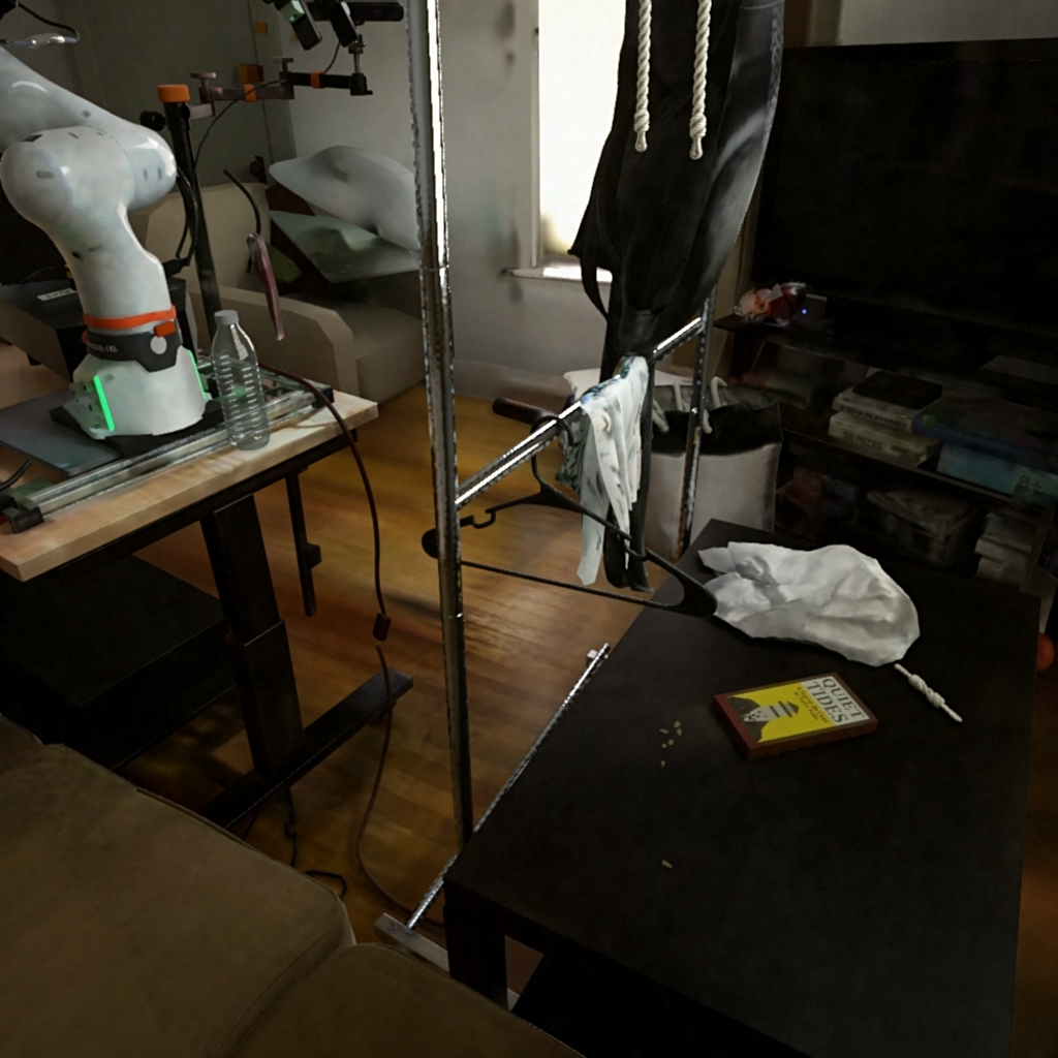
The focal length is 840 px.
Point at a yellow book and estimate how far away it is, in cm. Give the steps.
Position in the image: (780, 729)
Opposite edges: (727, 728), (861, 701)
Size in pixels = sqrt((861 - 727)^2 + (728 - 701)^2) = 137 px
True size: about 19.3 cm
Distance from the camera = focal length * true size / size in pixels = 840 * 19.3 / 137 = 118.3 cm
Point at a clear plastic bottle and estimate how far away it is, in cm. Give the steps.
Position in the image: (226, 348)
Opposite edges: (227, 324), (252, 450)
Size in pixels = sqrt((252 - 227)^2 + (450 - 324)^2) = 128 px
True size: about 18.3 cm
Distance from the camera = focal length * true size / size in pixels = 840 * 18.3 / 128 = 120.1 cm
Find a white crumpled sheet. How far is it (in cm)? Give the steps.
Position in the image: (751, 577)
Opposite edges: (712, 570), (917, 619)
Size in pixels = sqrt((917 - 712)^2 + (619 - 570)^2) = 211 px
True size: about 33.1 cm
Distance from the camera = focal length * true size / size in pixels = 840 * 33.1 / 211 = 131.8 cm
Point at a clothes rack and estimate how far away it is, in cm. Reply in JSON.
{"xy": [426, 69], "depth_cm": 60.4}
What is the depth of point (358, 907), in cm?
140.9
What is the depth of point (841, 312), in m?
2.352
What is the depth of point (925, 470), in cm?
217.2
